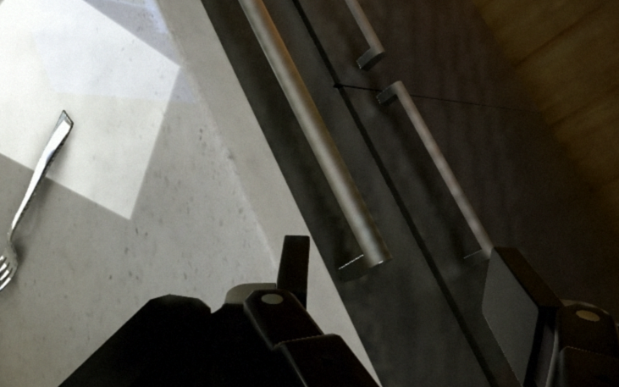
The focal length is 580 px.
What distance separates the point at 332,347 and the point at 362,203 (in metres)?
0.266

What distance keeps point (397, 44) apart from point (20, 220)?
42.1 centimetres

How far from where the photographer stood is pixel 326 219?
15.32 inches

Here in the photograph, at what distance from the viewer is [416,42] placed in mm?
691

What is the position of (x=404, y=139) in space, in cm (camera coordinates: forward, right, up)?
(53.3, 8.7, 5.0)

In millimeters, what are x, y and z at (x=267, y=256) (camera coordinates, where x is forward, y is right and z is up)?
(303, -22, -33)

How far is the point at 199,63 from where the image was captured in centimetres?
34.1

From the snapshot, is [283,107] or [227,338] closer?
[227,338]

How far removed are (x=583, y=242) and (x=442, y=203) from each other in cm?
34.8

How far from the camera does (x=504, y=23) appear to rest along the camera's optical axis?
1120 mm

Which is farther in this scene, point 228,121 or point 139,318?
point 228,121

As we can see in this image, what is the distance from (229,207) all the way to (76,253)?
16.4 cm

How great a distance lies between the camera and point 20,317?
47.6 cm

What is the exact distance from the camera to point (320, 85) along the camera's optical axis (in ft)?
1.574

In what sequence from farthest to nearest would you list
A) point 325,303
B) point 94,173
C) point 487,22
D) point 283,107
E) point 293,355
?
1. point 487,22
2. point 283,107
3. point 94,173
4. point 325,303
5. point 293,355

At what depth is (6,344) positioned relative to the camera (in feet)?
1.625

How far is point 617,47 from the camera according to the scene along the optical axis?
3.297ft

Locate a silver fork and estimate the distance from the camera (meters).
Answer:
(52, 144), 0.419 meters
